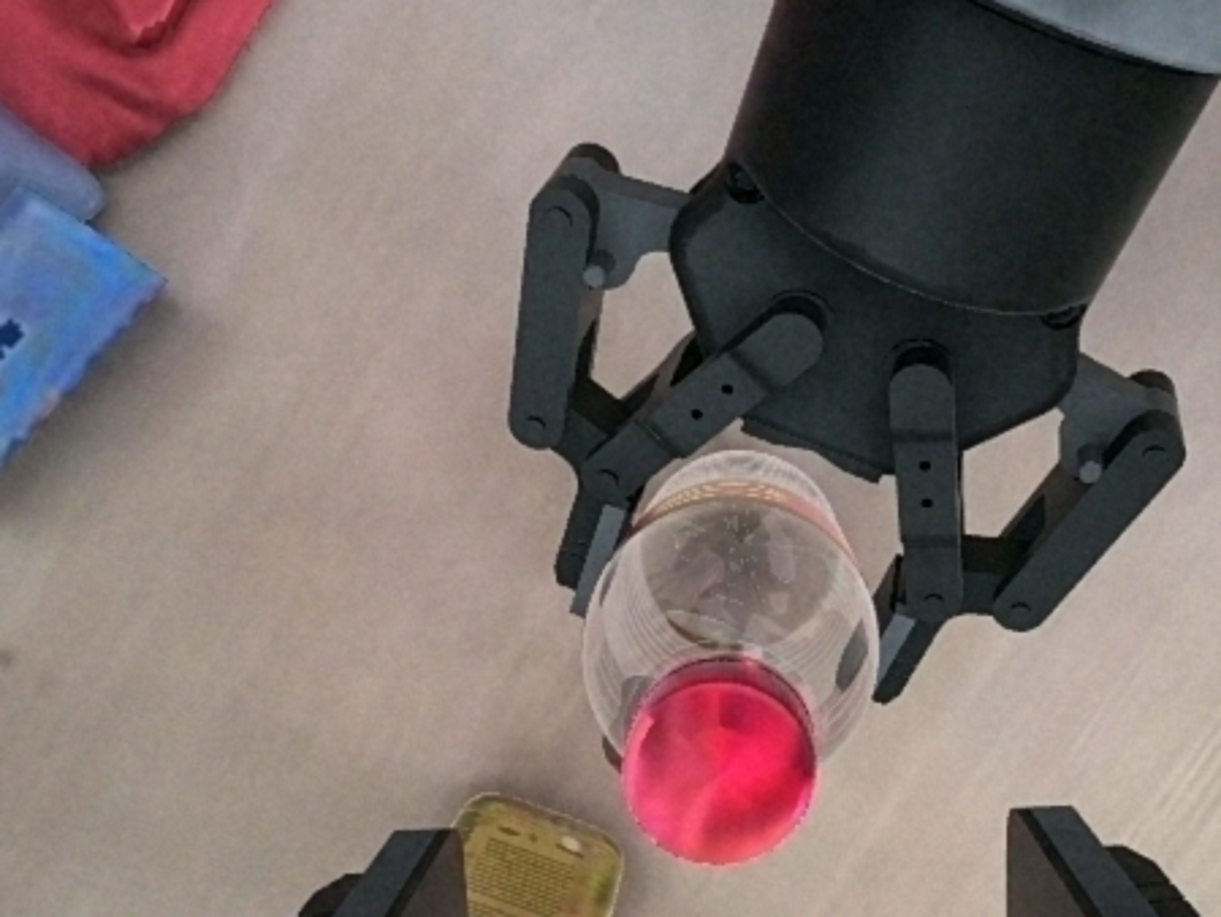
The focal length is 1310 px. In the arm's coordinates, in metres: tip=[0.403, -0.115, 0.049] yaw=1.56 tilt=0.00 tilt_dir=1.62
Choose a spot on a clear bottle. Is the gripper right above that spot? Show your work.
Clear bottle: pixel (782, 546)
Where the gripper would land: (734, 777)
Gap right in the picture ≈ 0.011 m
Gap up in the picture ≈ 0.025 m
Picture right, in the arm's axes = (cos(yaw), sin(yaw)) = (cos(1.56), sin(1.56)) = (0.011, 1.000)
Picture up, in the arm's axes = (-sin(yaw), cos(yaw)) = (-1.000, 0.011)
Move = gap right × picture right + gap up × picture up = 0.011 × (0.011, 1.000) + 0.025 × (-1.000, 0.011) = (-0.025, 0.011) m
Goal = tip + move = (0.403, -0.115) + (-0.025, 0.011) = (0.378, -0.104) m
Distance to move = √((-0.025)² + 0.011²) = 0.027 m
Lined up (within 0.02 m)? 0.027 ≥ 0.02, so no
